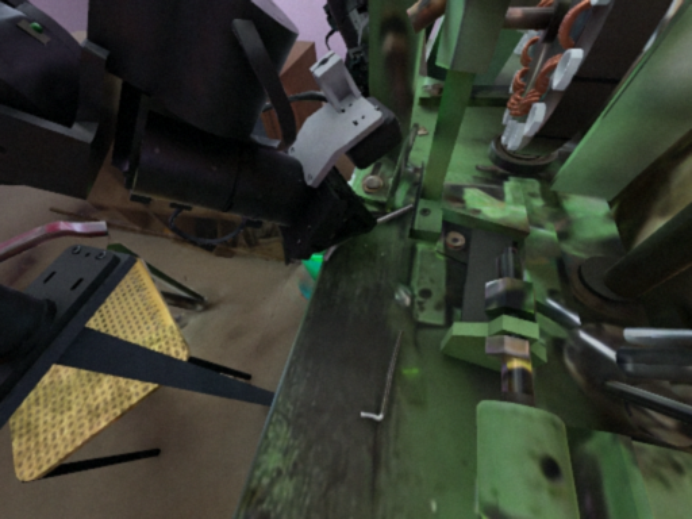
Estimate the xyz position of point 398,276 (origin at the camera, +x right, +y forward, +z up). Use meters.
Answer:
(0.054, 0.265, -0.018)

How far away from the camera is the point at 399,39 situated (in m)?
0.24

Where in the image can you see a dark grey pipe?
[627,285]

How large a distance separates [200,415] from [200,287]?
0.53 meters

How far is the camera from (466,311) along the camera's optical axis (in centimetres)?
22.3

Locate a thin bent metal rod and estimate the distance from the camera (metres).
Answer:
(365,412), 0.196 metres

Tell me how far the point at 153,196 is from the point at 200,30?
0.10 m

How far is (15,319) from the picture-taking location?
0.745 ft

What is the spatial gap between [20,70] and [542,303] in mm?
339

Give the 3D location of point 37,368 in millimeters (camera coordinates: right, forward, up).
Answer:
(-290, 240, -102)

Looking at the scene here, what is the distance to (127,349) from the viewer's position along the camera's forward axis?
0.34 m

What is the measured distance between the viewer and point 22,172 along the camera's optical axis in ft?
0.37

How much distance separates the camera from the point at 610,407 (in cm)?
18.6

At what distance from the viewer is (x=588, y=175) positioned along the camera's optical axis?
0.923 ft

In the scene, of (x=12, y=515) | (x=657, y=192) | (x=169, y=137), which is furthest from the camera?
(x=12, y=515)

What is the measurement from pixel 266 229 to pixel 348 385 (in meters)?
0.91

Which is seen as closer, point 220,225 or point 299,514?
point 299,514

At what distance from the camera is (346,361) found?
22.3cm

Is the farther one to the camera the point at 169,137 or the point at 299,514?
the point at 299,514
